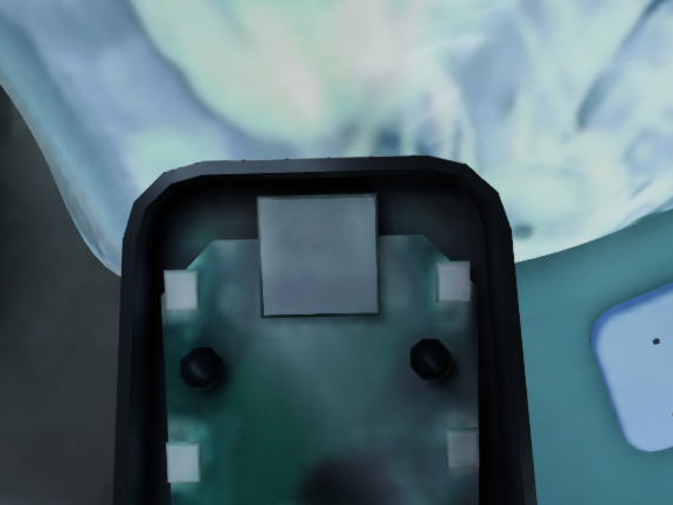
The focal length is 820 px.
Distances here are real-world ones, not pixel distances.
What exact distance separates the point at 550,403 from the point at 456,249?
15.9cm

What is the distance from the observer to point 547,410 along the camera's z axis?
224 mm

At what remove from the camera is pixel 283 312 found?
0.074 meters

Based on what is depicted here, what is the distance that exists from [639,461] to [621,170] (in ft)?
0.330

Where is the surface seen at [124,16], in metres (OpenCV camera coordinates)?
(-0.036, -0.039, 0.138)

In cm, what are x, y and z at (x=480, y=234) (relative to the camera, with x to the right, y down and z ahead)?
(1.3, -0.2, 7.6)

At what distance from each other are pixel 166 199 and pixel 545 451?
0.180 metres

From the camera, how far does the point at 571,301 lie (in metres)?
0.214

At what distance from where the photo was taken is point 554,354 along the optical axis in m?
0.219

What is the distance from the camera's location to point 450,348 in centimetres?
7.6

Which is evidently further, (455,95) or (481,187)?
(455,95)

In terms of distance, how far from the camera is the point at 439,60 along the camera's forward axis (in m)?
0.141

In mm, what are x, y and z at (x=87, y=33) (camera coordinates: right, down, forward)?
(-43, -38, 143)

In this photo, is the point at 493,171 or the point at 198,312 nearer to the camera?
the point at 198,312

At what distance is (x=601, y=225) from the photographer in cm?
18.3

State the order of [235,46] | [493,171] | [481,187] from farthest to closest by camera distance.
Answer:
[493,171] > [235,46] > [481,187]

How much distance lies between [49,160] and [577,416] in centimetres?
15.1

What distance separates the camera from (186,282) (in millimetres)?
75

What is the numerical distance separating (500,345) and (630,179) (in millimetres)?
109

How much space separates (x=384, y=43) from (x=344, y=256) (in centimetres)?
7.3

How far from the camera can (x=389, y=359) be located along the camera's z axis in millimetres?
76

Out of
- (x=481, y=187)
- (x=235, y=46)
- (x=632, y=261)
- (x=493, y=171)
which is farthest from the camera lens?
(x=632, y=261)

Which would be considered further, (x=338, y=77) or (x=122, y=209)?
(x=122, y=209)
